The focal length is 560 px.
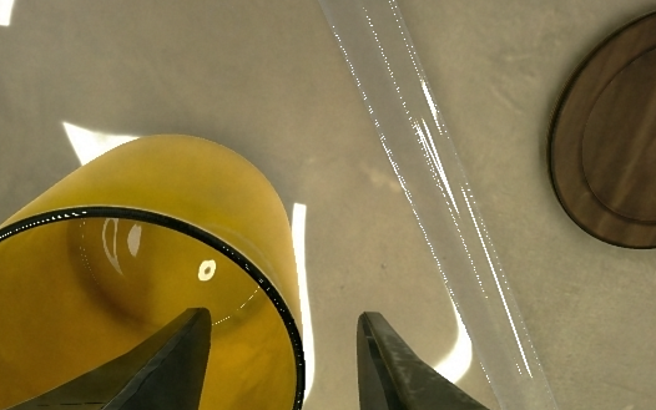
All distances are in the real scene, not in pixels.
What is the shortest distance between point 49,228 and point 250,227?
7.9 centimetres

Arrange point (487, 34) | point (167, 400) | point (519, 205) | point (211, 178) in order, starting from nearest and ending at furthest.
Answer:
point (167, 400), point (211, 178), point (487, 34), point (519, 205)

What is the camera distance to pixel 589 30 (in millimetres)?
200

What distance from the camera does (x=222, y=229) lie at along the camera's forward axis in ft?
0.422

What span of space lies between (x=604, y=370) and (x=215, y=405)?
176 millimetres

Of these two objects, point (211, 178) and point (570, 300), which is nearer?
point (211, 178)

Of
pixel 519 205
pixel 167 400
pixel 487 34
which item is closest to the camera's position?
pixel 167 400

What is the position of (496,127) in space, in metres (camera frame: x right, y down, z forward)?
(0.062, -0.028, 0.209)

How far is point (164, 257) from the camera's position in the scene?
0.206 m

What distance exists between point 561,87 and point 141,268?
0.549ft

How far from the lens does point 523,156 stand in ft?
0.702

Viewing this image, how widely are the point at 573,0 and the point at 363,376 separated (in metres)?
0.149

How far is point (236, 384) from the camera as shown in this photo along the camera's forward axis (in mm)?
183

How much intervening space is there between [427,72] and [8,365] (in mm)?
162

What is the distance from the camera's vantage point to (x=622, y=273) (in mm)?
234

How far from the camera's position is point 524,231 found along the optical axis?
0.737 ft

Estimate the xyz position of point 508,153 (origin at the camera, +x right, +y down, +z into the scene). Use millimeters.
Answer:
(68, -19, 213)

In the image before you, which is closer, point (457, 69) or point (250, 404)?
point (250, 404)

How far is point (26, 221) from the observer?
11.7 centimetres

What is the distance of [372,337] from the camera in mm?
125

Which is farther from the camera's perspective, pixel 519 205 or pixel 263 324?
pixel 519 205

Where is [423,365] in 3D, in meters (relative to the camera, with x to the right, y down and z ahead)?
(0.018, 0.030, 0.103)

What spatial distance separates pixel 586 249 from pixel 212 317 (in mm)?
153
